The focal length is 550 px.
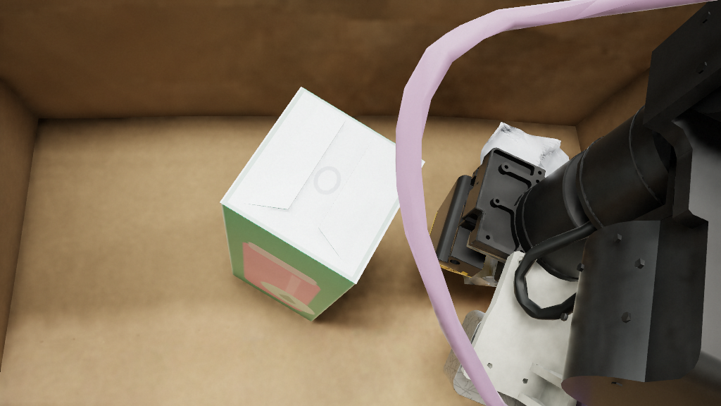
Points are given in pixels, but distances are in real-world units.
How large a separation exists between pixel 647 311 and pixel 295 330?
0.861ft

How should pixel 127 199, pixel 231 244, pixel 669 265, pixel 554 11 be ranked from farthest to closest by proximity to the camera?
pixel 127 199, pixel 231 244, pixel 669 265, pixel 554 11

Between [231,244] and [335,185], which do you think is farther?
[231,244]

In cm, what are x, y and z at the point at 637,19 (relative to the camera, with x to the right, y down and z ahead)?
(17.6, -11.7, 35.1)

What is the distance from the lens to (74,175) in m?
0.397

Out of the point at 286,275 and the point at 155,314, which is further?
the point at 155,314

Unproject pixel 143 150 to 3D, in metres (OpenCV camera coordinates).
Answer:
(-0.162, -0.039, 0.412)

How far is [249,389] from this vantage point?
377 millimetres

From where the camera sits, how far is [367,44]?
0.370 metres

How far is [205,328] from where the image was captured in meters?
0.383

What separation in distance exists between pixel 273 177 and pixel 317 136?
0.028 meters

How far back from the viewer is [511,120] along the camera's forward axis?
1.573 feet

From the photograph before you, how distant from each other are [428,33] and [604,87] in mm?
161

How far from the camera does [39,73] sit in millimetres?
350

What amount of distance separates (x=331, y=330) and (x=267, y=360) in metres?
0.050

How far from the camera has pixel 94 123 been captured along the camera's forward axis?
41.1 centimetres

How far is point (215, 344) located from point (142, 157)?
14.8cm

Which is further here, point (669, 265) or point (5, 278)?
point (5, 278)

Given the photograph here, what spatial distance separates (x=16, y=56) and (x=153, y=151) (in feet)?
0.356

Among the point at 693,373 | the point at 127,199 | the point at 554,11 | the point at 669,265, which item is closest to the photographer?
the point at 554,11

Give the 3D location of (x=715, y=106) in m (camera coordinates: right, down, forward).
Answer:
(0.106, -0.029, 0.165)

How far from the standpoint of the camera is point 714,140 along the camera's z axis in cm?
18.4

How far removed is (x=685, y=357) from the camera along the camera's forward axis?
15.7 centimetres
